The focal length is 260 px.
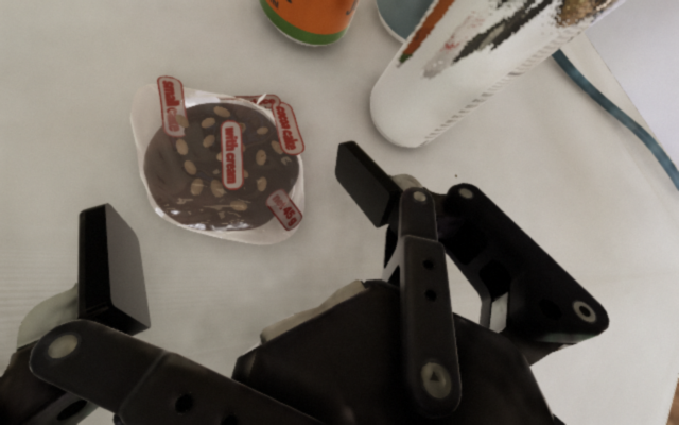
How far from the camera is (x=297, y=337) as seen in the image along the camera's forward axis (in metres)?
0.061

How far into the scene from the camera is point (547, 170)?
0.250m

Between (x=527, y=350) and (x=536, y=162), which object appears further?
(x=536, y=162)

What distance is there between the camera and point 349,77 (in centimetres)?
19.2

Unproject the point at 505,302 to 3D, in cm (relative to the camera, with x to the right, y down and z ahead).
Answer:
(5.2, 2.8, 8.0)

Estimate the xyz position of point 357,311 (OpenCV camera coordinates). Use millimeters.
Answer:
(4, 25, 66)

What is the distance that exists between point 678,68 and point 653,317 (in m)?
0.813

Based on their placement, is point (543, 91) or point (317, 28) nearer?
point (317, 28)

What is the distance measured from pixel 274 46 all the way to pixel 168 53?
0.064 m

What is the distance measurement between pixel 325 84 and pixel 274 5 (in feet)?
0.173

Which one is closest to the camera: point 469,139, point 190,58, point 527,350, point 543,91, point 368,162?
point 527,350

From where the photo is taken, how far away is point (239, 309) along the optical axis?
0.132 m

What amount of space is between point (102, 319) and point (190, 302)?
0.216ft

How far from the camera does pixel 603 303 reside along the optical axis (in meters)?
0.233

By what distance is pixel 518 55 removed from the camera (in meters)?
0.110

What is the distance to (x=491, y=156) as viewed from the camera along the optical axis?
0.226 metres

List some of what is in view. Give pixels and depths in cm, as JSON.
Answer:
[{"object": "dark teal cable", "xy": [590, 89], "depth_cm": 30.4}]

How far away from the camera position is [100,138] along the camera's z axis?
5.04 inches
